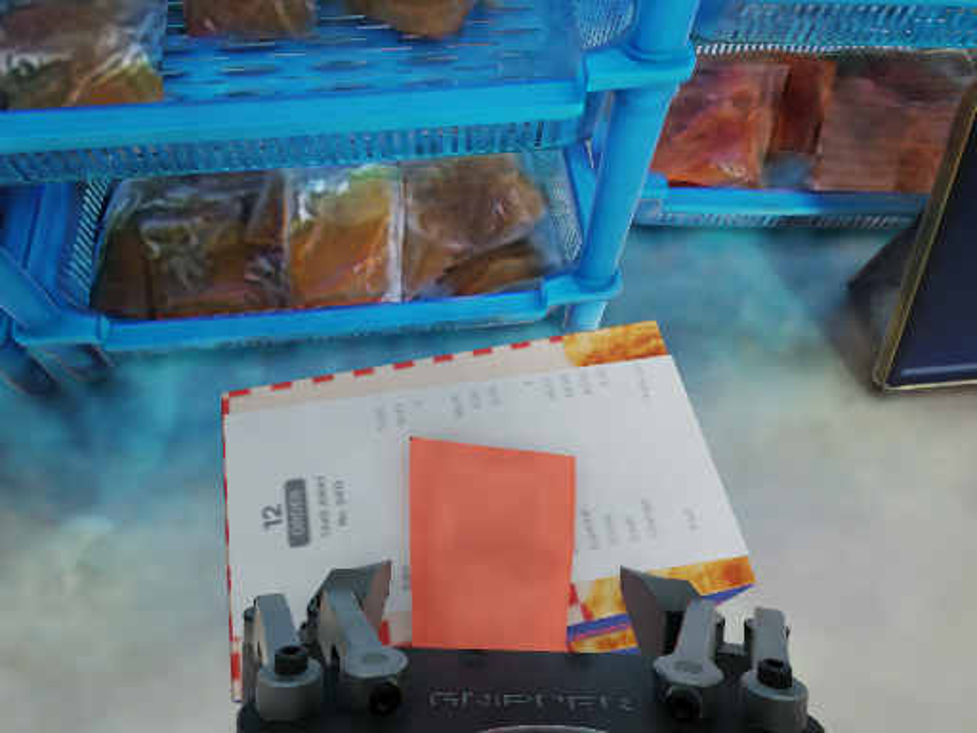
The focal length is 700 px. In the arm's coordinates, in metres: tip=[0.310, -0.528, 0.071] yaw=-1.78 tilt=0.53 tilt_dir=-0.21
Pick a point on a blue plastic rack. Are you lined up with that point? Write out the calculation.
Blue plastic rack: pixel (542, 86)
Spot straight below the gripper: (502, 573)
Gap right in the image: about 0.009 m
Gap up in the image: about 0.159 m
Image right, in the arm's axes = (cos(yaw), sin(yaw)) = (cos(-1.78), sin(-1.78)) = (-0.208, -0.978)
Image up, in the arm's axes = (-sin(yaw), cos(yaw)) = (0.978, -0.208)
Move = gap right * image right + gap up * image up = 0.009 * (-0.208, -0.978) + 0.159 * (0.978, -0.208) = (0.154, -0.042) m
Goal = tip + move = (0.310, -0.528) + (0.154, -0.042) = (0.464, -0.570) m
Distance to move = sqrt(0.154^2 + (-0.042)^2) = 0.160 m
Lined up (within 0.02 m)? 0.160 >= 0.02, so no
